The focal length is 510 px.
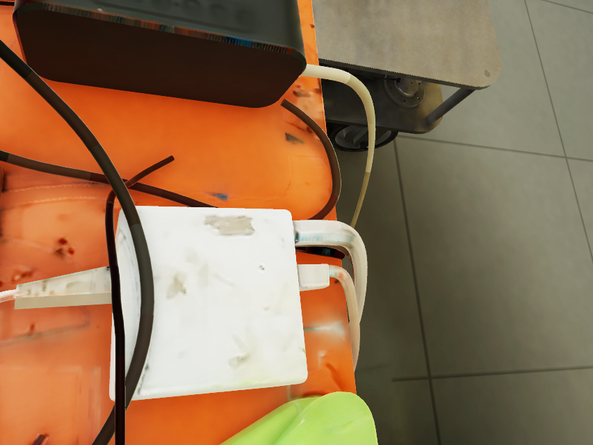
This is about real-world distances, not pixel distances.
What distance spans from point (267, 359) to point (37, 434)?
0.359 ft

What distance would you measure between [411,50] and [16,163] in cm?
72.0

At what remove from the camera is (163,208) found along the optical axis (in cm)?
24.3

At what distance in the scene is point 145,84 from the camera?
29.3cm

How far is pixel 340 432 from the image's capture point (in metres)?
0.253

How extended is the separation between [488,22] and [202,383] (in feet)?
3.019

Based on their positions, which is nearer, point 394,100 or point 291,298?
point 291,298

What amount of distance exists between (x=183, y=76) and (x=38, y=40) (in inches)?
2.97

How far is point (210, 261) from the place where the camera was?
9.60 inches

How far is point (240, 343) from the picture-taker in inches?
9.33

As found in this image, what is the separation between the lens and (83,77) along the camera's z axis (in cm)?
28.1

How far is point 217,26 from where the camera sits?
0.260 m

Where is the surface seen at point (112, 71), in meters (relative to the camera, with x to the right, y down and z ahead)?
(-0.101, -0.083, 0.278)

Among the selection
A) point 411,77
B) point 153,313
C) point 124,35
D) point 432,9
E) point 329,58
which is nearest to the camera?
point 153,313

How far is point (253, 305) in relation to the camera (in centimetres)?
24.5

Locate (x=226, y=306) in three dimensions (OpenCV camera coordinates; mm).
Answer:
(-33, 39, 240)

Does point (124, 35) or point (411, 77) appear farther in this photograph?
point (411, 77)

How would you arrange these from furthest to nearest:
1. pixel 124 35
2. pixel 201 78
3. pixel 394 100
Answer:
pixel 394 100 → pixel 201 78 → pixel 124 35

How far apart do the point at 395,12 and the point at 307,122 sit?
61.4cm

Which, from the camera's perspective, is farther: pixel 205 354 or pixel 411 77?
pixel 411 77

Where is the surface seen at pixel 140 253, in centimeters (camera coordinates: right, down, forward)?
(-7.0, 1.4, 22.7)

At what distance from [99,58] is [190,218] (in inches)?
4.00

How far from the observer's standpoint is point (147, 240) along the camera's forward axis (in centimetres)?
23.5
